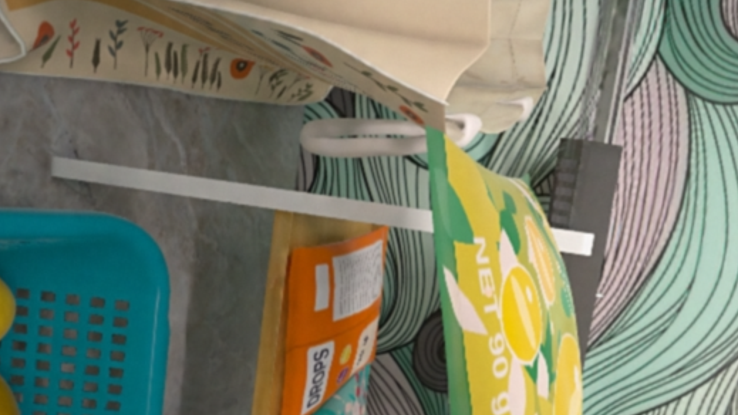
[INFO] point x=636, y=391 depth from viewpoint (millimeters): 586
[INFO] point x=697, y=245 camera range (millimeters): 570
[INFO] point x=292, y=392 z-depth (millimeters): 369
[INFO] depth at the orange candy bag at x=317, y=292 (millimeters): 371
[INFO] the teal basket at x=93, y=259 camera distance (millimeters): 349
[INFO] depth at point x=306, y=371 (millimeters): 372
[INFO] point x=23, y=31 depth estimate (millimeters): 352
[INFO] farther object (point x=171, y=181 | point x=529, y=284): point x=171, y=181
